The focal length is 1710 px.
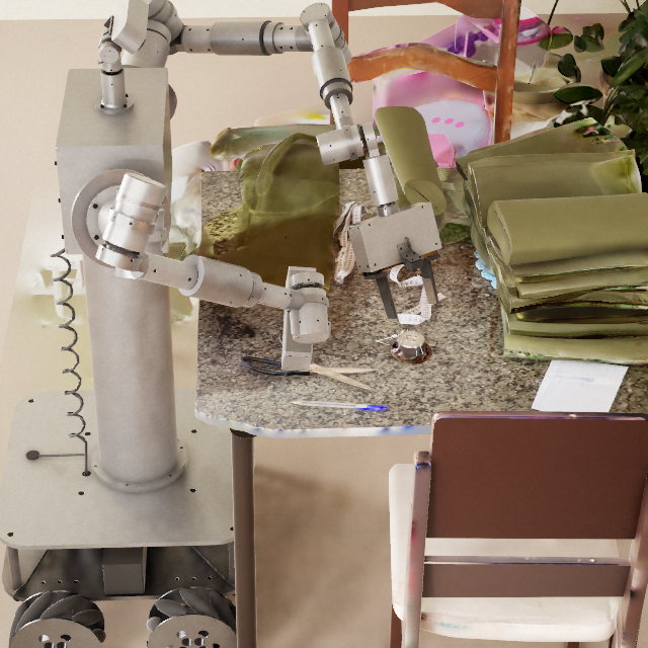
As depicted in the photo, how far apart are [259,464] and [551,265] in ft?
3.705

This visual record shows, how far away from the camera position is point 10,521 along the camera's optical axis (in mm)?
3279

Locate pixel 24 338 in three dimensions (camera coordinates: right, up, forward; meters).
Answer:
(-0.755, -0.037, 4.303)

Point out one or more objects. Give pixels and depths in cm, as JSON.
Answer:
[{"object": "brown wooden chair", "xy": [486, 544], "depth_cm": 300.7}, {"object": "pin holder", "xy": [413, 350], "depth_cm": 297.8}, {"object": "rolled green fabric", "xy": [412, 166], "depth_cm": 330.8}]

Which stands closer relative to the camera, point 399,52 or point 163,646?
point 163,646

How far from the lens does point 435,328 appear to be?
3066 millimetres

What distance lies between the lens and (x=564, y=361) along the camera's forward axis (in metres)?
2.977

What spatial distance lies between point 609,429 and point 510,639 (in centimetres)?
50.4

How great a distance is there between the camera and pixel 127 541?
323.7cm

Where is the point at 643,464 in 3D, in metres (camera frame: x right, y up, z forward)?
(0.485, -0.213, 2.590)

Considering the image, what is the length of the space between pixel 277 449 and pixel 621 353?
3.901 ft

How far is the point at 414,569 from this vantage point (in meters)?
2.720

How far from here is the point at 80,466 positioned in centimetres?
341.9

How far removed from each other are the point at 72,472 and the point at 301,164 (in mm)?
774

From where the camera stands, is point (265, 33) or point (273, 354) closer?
point (273, 354)

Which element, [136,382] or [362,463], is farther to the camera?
[362,463]

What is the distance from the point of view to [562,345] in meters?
2.978

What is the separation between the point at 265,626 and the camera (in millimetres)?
3475
